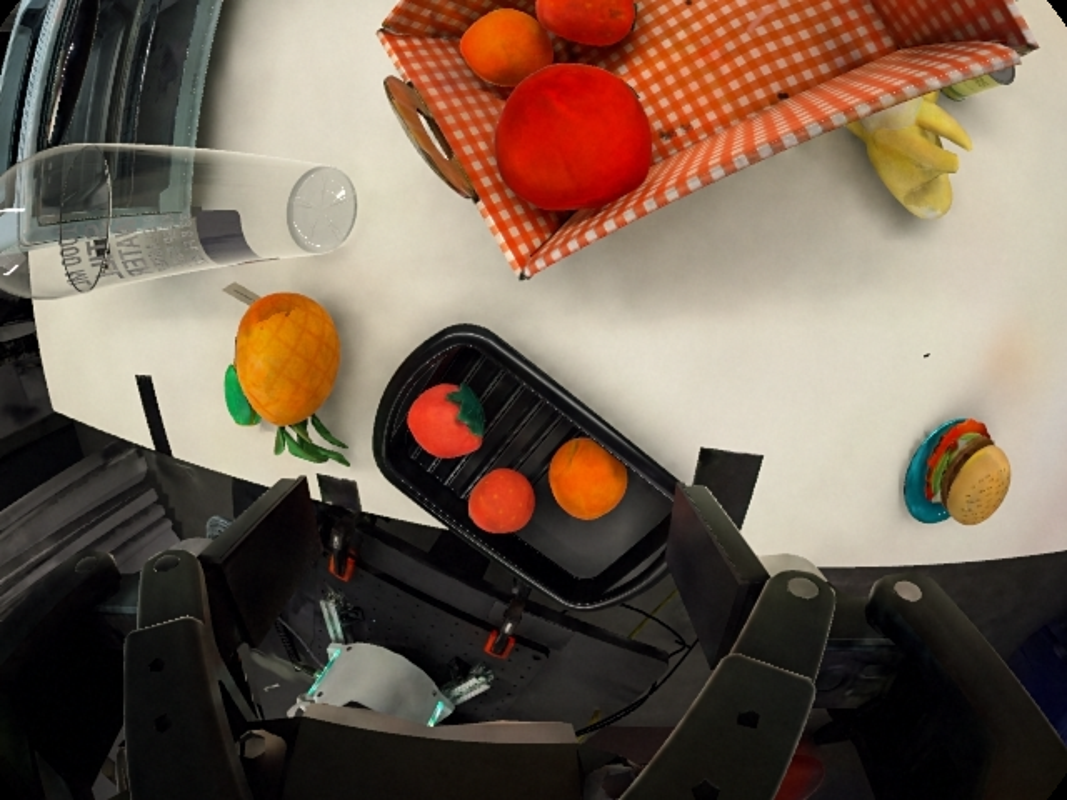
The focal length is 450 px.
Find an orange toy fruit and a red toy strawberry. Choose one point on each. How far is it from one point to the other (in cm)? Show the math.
Orange toy fruit: at (599, 487), depth: about 29.1 cm
Red toy strawberry: at (455, 427), depth: about 29.3 cm
Gap across the image: about 10.3 cm
Depth gap = 29.3 - 29.1 = 0.2 cm
Total distance = sqrt(gap across the image^2 + depth gap^2) = sqrt(10.3^2 + 0.2^2) = 10.3 cm
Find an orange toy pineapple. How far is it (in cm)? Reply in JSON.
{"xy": [287, 367], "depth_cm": 28.0}
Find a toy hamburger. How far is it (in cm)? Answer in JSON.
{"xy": [962, 455], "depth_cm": 22.8}
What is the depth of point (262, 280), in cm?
34.5
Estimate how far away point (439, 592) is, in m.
0.476
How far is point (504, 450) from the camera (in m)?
0.346
